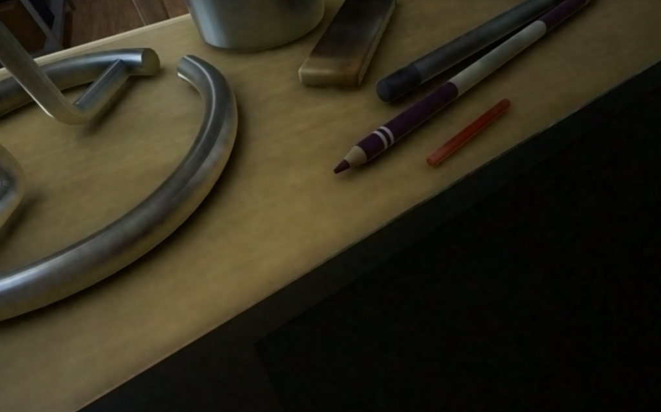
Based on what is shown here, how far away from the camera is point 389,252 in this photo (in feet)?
0.246

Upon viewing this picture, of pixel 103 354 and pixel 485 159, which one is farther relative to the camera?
pixel 485 159

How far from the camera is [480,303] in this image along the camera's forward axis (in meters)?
0.066

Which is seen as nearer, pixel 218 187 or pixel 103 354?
pixel 103 354

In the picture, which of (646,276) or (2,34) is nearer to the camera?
(646,276)

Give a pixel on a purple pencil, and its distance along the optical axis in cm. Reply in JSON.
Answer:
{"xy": [388, 132], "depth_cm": 11.3}

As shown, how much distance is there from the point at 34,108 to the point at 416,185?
0.178 m

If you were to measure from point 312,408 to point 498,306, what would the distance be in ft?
0.125

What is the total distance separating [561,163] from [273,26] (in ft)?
0.450

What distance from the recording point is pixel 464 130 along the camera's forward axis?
4.48 inches

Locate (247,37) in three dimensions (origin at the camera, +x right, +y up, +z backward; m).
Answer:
(-0.039, 0.081, -0.166)

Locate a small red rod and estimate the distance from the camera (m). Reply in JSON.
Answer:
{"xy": [456, 141], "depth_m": 0.111}

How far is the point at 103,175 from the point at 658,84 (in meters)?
0.180

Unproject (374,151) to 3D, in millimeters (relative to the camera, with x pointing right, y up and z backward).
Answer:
(14, 17, -110)

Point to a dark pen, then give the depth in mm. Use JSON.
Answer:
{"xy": [386, 91], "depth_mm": 127}

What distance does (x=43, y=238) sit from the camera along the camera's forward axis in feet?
0.359

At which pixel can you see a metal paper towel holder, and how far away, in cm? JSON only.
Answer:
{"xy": [82, 258], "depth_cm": 8.8}

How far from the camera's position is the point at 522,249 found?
72mm

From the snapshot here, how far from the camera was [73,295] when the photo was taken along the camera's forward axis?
0.095m

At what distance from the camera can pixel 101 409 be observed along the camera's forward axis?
62 millimetres

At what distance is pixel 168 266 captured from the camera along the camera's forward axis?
9.7 centimetres
